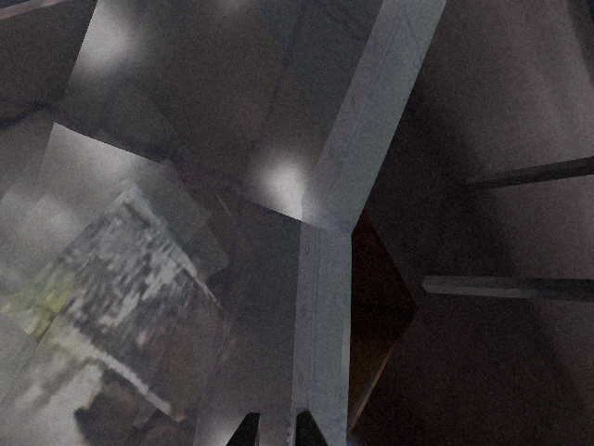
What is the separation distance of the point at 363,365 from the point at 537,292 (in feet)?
2.35

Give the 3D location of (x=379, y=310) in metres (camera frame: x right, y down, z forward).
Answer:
(0.124, 0.132, 0.605)

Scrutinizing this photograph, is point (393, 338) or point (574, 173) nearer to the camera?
point (393, 338)

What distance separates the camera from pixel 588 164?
120.8 cm

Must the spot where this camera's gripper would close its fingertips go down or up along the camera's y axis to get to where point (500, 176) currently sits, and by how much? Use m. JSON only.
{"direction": "up", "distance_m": 0.217}

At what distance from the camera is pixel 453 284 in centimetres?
118.5

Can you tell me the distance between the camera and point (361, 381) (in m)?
0.51

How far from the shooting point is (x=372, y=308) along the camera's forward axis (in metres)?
0.62

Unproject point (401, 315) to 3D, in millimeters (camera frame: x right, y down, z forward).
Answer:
(148, 131, 571)

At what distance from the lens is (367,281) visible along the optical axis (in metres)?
0.59

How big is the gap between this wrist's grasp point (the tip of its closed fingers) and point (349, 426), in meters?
0.41

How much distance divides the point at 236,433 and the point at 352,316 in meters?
0.56

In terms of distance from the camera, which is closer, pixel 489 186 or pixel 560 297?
pixel 560 297

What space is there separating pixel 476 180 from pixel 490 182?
51 mm

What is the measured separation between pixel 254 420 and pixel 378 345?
479 mm

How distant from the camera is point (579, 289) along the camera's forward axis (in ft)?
3.11

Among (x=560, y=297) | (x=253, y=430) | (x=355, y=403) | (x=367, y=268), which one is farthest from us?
(x=560, y=297)

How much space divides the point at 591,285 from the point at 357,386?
0.75m

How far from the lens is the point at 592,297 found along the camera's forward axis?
0.94 m

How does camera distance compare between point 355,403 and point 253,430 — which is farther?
point 355,403

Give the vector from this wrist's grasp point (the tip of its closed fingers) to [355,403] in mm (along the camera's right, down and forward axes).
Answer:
(75, 165, 383)

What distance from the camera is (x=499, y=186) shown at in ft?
4.68

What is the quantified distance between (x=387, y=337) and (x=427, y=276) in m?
0.78

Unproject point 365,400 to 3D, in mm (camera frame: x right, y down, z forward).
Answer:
(82, 213, 485)

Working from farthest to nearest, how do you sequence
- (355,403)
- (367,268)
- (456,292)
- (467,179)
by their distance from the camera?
(467,179) > (456,292) > (367,268) > (355,403)

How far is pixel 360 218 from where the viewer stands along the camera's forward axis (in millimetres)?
519
